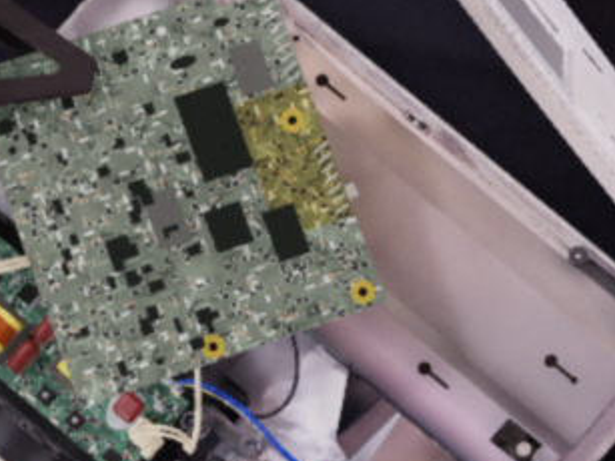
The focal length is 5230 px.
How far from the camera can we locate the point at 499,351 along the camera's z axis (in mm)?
2233

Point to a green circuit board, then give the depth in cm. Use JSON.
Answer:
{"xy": [153, 173], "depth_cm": 217.9}

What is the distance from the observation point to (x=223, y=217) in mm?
2177

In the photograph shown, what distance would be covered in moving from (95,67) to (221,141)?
6.1cm

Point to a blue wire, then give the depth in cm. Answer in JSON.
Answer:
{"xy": [283, 451], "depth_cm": 226.4}

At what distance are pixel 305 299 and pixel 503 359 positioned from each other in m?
0.105

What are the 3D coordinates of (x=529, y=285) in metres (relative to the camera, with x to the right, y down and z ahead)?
(0.096, 0.024, 2.258)

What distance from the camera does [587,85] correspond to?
210.8 centimetres

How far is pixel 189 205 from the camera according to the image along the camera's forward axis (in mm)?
2178

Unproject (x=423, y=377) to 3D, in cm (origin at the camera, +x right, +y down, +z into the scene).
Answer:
(4.9, 6.3, 222.5)

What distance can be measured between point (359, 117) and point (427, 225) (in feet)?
0.210

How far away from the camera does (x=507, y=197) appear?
2269 mm

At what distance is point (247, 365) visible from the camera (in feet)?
7.553

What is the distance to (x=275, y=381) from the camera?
90.54 inches

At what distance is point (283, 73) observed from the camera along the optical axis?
2192mm

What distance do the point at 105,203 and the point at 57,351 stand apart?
0.420ft
